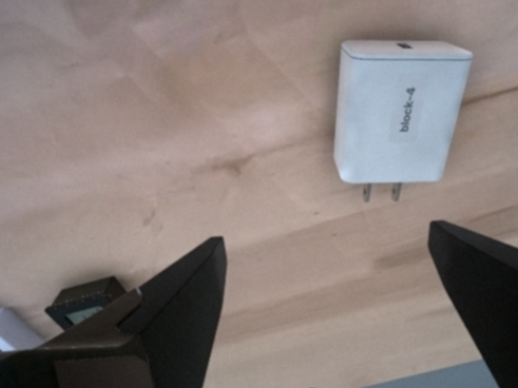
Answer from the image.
the white block at [394, 90] width (real) ... 4.2 cm.
distance camera to the white block at [394, 90] ... 11.8 cm.
length (the white block at [394, 90]) ... 6.2 cm.
